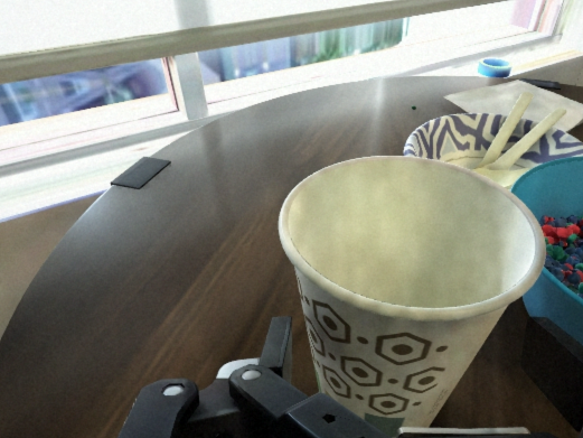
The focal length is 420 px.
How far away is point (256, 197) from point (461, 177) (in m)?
0.218

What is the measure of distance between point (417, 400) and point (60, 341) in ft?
0.672

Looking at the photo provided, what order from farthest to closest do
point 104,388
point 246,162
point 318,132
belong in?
point 318,132, point 246,162, point 104,388

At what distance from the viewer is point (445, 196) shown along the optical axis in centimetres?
17.5

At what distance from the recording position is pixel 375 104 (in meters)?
0.520

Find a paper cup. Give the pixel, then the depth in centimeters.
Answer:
[406,275], 20.3 centimeters

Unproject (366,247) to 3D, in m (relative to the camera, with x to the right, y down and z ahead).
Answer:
(0.036, 0.013, 0.197)

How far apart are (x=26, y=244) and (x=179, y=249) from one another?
1.912 feet

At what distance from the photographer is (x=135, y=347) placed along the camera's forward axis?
0.793 feet

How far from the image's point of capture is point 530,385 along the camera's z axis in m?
0.208

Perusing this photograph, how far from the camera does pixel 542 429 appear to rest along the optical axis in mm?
189

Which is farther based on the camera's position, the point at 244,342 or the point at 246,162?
the point at 246,162

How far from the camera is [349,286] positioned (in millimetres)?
206

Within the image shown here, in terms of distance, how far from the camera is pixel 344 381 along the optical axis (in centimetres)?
15.3

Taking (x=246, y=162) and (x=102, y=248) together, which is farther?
(x=246, y=162)

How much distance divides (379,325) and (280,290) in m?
0.159

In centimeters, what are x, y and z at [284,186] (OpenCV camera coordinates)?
(-0.5, -2.8, 37.6)

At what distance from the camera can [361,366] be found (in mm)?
139
